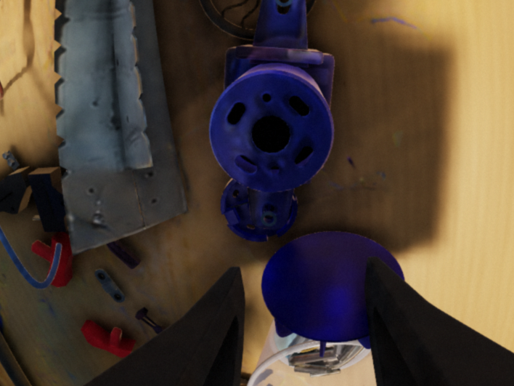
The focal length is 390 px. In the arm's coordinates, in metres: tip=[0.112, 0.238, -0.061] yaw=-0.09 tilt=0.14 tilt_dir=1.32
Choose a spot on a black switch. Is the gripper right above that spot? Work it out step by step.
Black switch: at (11, 187)
Spot straight below the gripper: (299, 224)
Gap right in the image ≈ -0.118 m
Gap up in the image ≈ 0.023 m
Image right, in the arm's axes = (cos(yaw), sin(yaw)) = (cos(-0.09), sin(-0.09)) = (0.996, -0.090)
Image up, in the arm's axes = (-sin(yaw), cos(yaw)) = (0.090, 0.996)
Move = gap right × image right + gap up × image up = -0.118 × (0.996, -0.090) + 0.023 × (0.090, 0.996) = (-0.115, 0.034) m
Goal = tip + move = (0.112, 0.238) + (-0.115, 0.034) = (-0.003, 0.272) m
Length of the move = √((-0.115)² + 0.034²) = 0.120 m
Lined up (within 0.02 m)? 0.120 ≥ 0.02, so no
